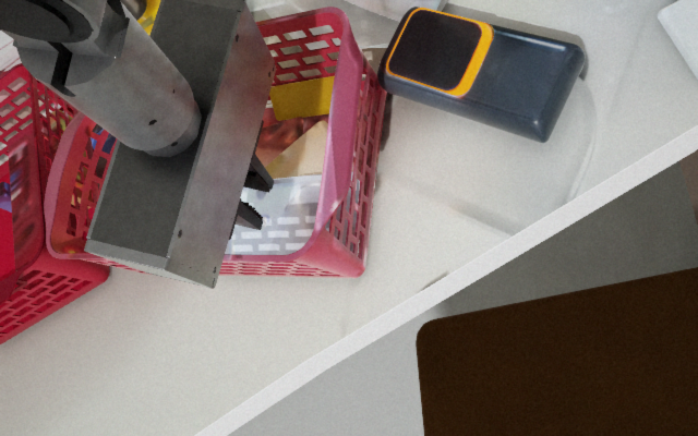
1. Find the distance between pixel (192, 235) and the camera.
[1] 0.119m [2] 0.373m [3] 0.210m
2
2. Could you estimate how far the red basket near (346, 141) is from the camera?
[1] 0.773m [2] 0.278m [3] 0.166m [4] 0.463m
4
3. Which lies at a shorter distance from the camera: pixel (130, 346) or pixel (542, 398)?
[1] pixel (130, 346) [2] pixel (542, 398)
1
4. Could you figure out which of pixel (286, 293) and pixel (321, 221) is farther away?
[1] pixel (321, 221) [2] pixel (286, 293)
2
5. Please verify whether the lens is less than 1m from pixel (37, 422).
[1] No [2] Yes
2
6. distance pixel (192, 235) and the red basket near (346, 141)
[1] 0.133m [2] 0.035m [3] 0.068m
1
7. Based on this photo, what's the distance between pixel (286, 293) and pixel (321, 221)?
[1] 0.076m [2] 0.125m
2
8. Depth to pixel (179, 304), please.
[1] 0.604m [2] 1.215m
1
